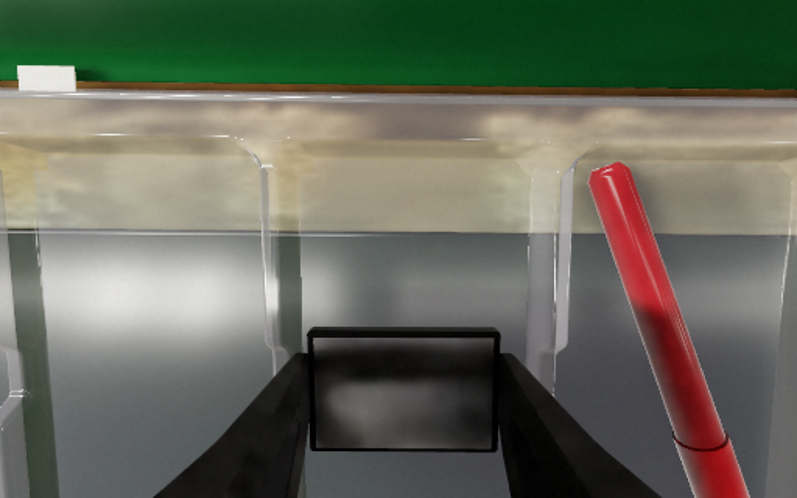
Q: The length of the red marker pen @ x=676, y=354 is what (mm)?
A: Around 93 mm long.
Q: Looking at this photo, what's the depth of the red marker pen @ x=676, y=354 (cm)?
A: That's 11.2 cm.
